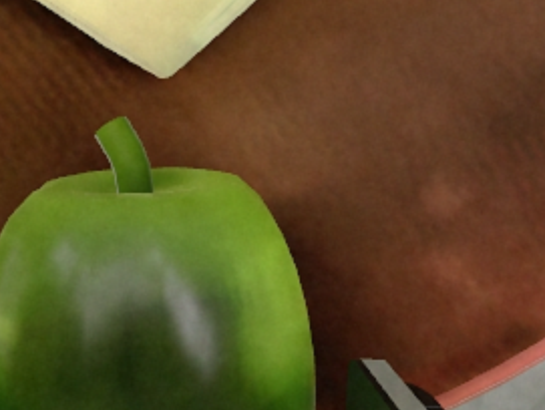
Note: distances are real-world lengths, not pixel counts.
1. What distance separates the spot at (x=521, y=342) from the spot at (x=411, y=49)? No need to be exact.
9 cm
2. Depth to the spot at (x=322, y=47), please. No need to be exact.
19 cm
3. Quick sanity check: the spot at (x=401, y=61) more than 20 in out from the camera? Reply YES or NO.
NO
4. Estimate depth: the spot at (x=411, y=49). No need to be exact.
19 cm
